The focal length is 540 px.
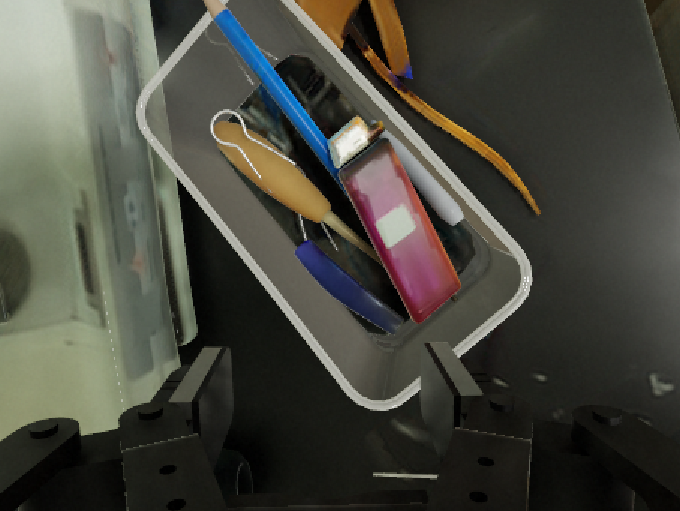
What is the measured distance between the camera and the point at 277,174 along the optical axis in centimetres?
22.8

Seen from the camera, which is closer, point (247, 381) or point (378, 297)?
point (378, 297)

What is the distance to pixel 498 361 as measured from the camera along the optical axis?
0.791 ft

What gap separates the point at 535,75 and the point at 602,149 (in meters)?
0.042

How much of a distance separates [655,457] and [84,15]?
22.4 centimetres

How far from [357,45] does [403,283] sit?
4.33 inches

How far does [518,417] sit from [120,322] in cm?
15.2

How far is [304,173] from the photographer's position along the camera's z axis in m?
0.239

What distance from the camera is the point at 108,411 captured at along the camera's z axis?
20.0 centimetres

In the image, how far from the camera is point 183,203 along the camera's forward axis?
270 mm

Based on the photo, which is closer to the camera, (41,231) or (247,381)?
(41,231)

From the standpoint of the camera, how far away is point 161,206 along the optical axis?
0.252m

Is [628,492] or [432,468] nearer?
[628,492]

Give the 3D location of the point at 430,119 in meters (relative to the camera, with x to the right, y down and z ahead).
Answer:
(0.040, -0.060, 0.238)

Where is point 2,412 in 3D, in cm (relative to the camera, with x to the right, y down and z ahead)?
(-13.0, 6.1, 20.9)

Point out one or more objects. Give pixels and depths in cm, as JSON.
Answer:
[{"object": "wooden handled awl", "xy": [318, 209], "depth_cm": 22.9}, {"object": "blue pen cap", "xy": [342, 279], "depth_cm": 22.9}, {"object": "blue pencil", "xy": [231, 27], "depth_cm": 19.9}]

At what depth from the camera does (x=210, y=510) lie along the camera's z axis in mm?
71

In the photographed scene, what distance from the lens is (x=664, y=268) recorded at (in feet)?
0.739
